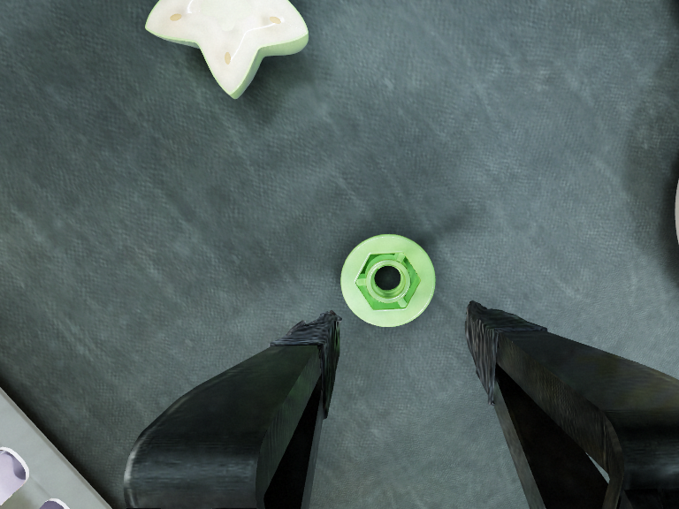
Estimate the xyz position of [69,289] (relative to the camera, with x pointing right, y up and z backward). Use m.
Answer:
(-0.105, -0.014, -0.195)

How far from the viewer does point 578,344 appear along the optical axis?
0.103m

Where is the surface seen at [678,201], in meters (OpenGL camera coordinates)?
(0.118, 0.018, -0.161)

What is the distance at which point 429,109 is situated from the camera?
6.95 inches

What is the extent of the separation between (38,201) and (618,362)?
19.9cm

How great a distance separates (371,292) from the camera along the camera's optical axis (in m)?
0.175

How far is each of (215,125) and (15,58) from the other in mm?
74

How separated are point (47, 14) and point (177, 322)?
0.120 metres

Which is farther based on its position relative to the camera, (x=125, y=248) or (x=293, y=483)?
(x=125, y=248)

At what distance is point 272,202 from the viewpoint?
185mm

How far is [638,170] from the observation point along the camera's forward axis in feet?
0.576

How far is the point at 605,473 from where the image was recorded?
196mm

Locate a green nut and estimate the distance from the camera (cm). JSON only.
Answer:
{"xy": [412, 286], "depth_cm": 18.1}

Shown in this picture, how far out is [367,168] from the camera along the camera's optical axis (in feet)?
0.595

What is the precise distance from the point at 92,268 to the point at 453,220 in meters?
0.141

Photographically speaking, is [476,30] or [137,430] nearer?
[476,30]

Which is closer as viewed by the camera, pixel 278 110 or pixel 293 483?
pixel 293 483

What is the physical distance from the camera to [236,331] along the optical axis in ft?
0.638
